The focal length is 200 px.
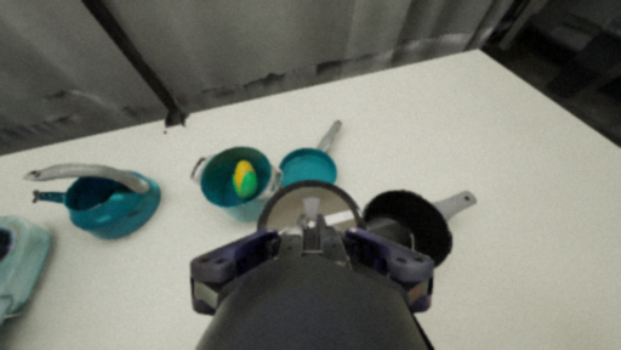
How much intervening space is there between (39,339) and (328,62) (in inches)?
36.66

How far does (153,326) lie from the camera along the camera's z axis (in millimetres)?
283

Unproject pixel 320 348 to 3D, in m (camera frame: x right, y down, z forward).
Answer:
(0.002, 0.030, 0.034)

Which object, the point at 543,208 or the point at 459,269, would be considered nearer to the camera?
the point at 459,269

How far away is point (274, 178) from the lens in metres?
0.31

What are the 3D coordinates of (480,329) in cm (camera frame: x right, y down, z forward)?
(24.1, 21.8, 27.8)

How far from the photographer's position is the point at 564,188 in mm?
388

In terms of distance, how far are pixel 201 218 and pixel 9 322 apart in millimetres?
285

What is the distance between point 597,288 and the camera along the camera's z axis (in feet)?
0.99

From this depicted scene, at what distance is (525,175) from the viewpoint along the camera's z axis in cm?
40.4

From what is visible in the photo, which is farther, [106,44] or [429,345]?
[106,44]

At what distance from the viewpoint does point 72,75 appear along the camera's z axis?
0.50m

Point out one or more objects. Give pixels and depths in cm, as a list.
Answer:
- teal kettle (87,204): 35.7 cm

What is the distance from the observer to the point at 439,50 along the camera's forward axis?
96.3 cm

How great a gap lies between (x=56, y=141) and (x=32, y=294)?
0.60 m

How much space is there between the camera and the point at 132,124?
65.7cm

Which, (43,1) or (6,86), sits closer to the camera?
(43,1)

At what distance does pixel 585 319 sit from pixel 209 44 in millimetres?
921
